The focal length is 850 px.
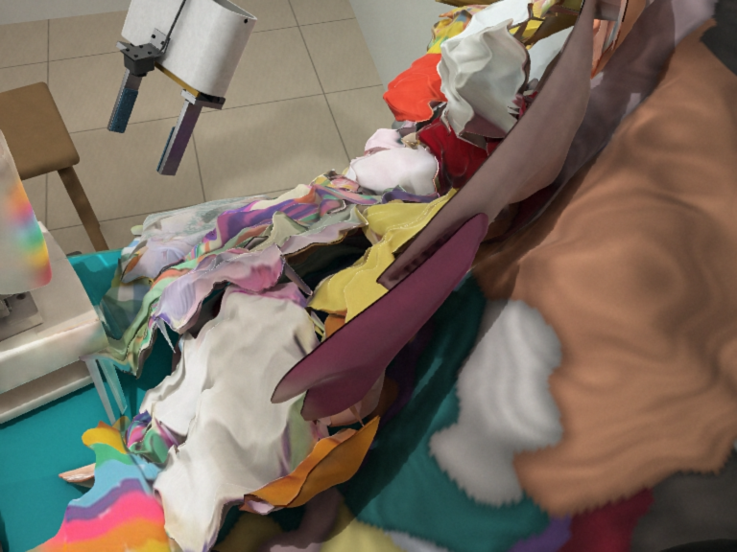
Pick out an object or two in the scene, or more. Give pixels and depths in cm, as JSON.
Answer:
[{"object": "stool", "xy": [53, 151], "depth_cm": 185.5}, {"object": "multicoloured patterned cloth", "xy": [250, 236], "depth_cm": 90.0}, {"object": "white cloth", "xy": [467, 76], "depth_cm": 82.1}, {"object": "plum cloth", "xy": [397, 313], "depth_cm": 54.6}]

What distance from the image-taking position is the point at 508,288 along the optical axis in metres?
0.63

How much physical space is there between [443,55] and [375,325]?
40.8 centimetres

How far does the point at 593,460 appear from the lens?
55.9 centimetres

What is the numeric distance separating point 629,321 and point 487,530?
17.8cm

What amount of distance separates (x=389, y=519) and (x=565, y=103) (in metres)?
0.34

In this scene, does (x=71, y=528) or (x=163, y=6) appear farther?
(x=163, y=6)

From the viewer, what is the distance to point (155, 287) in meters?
0.91

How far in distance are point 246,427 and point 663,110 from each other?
0.43 metres

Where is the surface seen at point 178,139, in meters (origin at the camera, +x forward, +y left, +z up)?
(0.905, 0.203, 0.145)

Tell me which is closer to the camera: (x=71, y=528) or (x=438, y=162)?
(x=71, y=528)

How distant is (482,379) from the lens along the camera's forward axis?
593mm

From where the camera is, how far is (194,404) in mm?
768

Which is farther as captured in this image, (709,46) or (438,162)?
(438,162)

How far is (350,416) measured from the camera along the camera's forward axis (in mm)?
642

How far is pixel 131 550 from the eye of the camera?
647mm

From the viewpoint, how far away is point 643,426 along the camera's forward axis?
567mm

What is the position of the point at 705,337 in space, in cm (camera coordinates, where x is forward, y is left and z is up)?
(61.6, -24.4, -4.5)
